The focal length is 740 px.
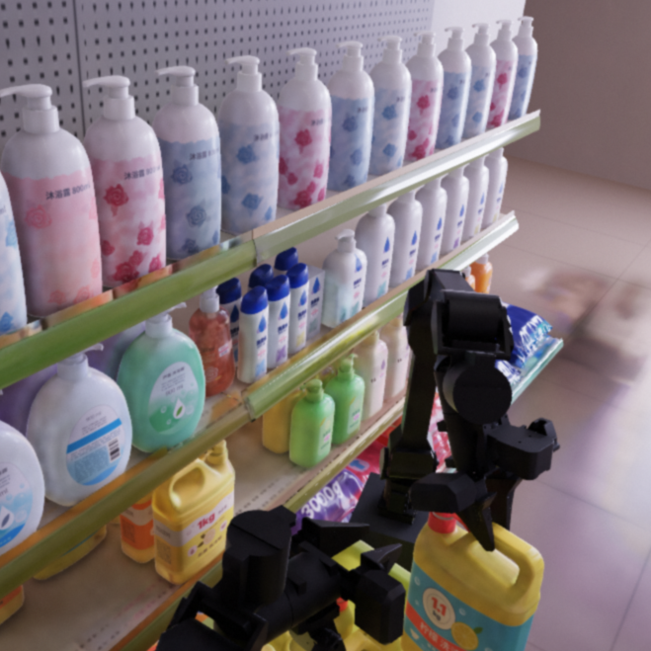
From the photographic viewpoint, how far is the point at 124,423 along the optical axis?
3.237 ft

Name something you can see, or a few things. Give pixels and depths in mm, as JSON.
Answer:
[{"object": "yellow bottle", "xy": [479, 613], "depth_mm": 805}, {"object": "green oval bottle", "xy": [151, 366], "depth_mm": 1000}, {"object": "white oval bottle", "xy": [96, 441], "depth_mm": 951}]

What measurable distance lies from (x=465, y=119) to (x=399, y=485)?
0.859 m

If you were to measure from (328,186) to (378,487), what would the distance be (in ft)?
1.743

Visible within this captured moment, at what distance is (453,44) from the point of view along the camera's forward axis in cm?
148.5

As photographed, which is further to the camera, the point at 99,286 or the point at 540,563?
the point at 99,286

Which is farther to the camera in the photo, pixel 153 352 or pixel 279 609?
pixel 153 352

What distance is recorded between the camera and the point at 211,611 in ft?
2.126

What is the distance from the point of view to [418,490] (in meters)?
0.753

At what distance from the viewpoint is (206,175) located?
37.28 inches

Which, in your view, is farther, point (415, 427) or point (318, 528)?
point (415, 427)

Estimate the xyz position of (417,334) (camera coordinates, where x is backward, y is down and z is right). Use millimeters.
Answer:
(-1037, 12, 129)

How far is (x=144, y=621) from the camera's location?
46.79 inches

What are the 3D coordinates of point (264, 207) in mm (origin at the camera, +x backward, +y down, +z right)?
(-1078, -171, -89)

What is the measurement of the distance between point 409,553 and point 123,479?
18.89 inches

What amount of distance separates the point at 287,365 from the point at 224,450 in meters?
0.181

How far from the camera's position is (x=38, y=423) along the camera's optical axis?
2.949 feet

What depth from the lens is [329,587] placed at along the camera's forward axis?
723mm
